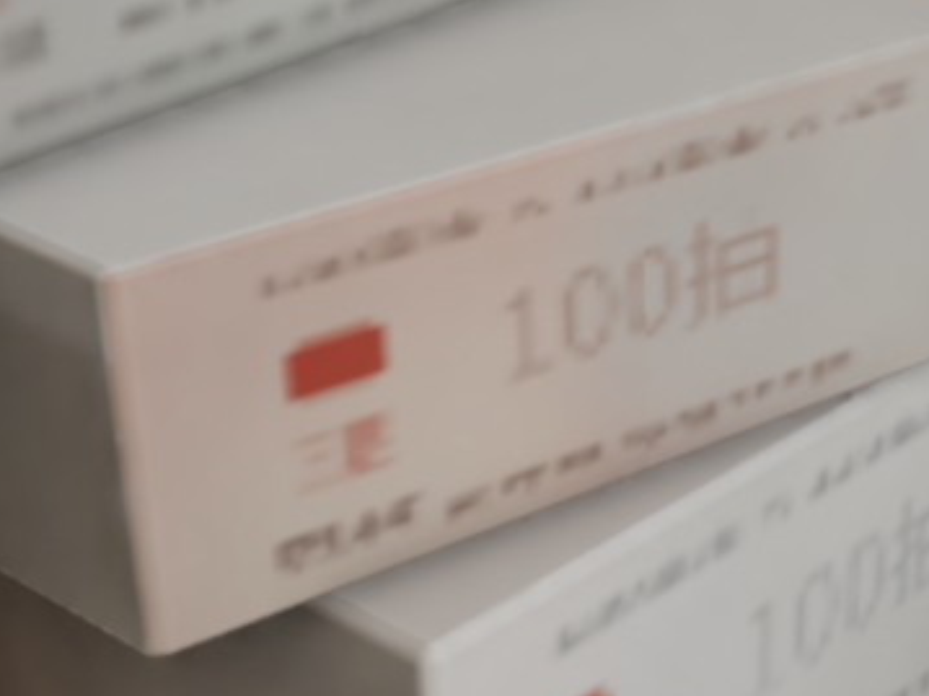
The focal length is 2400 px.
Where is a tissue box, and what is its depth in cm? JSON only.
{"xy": [40, 384], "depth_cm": 25.0}
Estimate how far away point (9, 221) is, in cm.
24.6
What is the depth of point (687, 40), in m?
0.29
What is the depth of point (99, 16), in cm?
25.9
